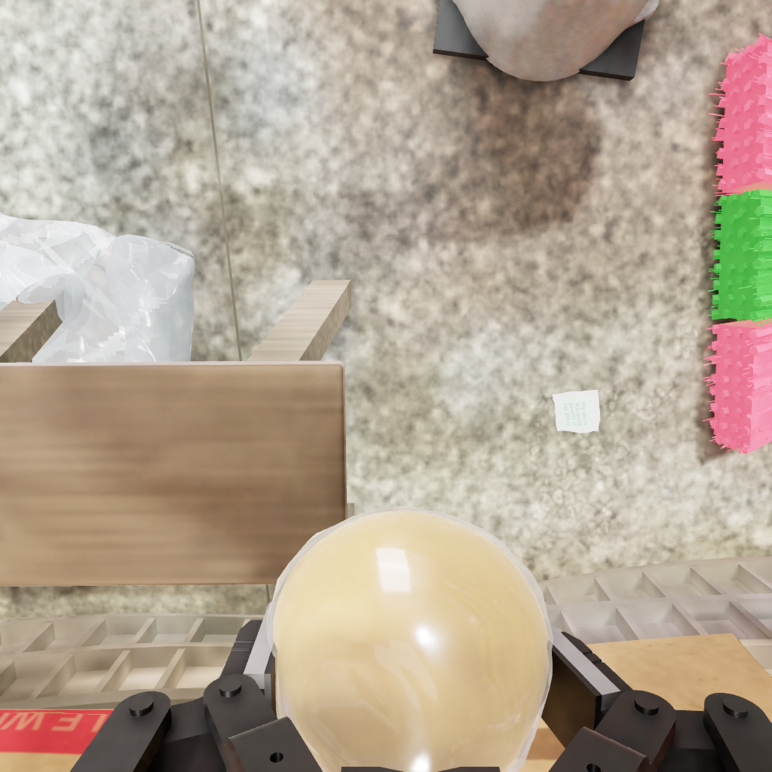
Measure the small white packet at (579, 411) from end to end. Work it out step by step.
True size ~ 4.0 cm
Opposite edges: (555, 414), (599, 409)
Size in pixels = sqrt((599 - 555)**2 + (414 - 409)**2) = 44 px
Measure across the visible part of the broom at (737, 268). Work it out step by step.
True size ~ 33.4 cm
Opposite edges: (737, 49), (737, 451)
Size in pixels = 451 - 49 = 402 px
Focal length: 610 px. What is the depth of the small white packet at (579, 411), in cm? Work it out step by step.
Distance = focal length * true size / size in pixels = 610 * 4.0 / 44 = 55.5 cm
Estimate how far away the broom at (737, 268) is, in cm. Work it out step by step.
Distance = focal length * true size / size in pixels = 610 * 33.4 / 402 = 50.7 cm
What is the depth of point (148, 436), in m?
0.35
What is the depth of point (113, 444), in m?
0.35
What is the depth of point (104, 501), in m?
0.35
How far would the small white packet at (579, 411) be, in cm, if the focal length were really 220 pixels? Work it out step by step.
Distance = focal length * true size / size in pixels = 220 * 4.0 / 44 = 20.0 cm
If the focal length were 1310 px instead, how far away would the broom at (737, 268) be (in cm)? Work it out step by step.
Distance = focal length * true size / size in pixels = 1310 * 33.4 / 402 = 108.8 cm
